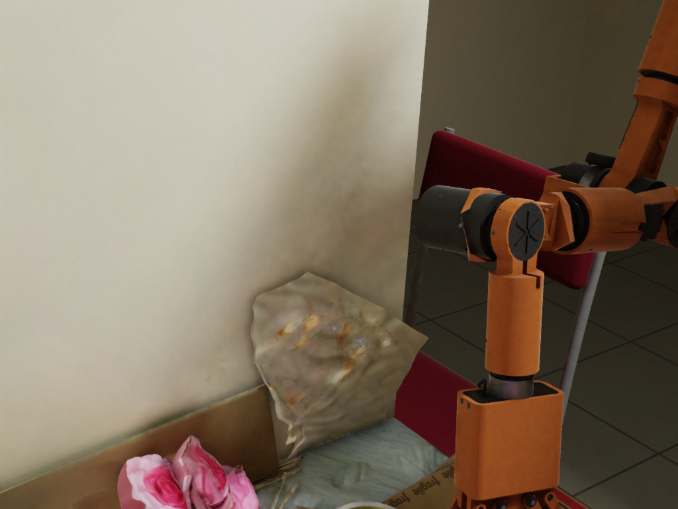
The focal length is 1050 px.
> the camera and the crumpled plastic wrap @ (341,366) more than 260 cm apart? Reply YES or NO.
NO
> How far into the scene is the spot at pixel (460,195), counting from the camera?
86 cm
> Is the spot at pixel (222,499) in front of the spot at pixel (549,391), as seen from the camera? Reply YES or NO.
NO
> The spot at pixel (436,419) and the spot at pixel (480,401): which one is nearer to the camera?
The spot at pixel (480,401)
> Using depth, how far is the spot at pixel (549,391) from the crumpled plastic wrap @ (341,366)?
32 cm
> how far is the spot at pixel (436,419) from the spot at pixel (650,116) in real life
76 cm
